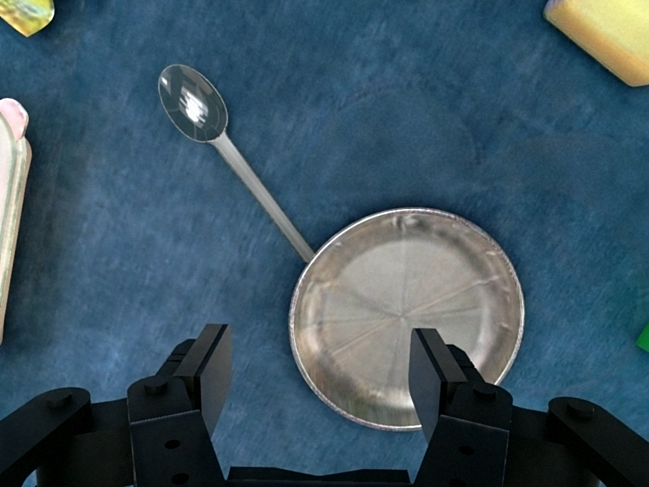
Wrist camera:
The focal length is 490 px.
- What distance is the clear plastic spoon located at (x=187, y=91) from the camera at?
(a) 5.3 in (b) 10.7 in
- (b) 10.7 in
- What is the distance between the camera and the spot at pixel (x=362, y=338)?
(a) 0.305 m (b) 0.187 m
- (a) 0.305 m
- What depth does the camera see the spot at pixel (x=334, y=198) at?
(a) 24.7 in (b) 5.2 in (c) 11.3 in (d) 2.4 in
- (c) 11.3 in
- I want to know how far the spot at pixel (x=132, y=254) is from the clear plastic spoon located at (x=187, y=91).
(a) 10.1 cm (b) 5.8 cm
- (a) 10.1 cm
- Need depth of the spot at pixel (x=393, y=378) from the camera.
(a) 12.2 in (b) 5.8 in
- (a) 12.2 in
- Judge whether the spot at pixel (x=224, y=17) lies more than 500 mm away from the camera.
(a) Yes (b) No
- (b) No
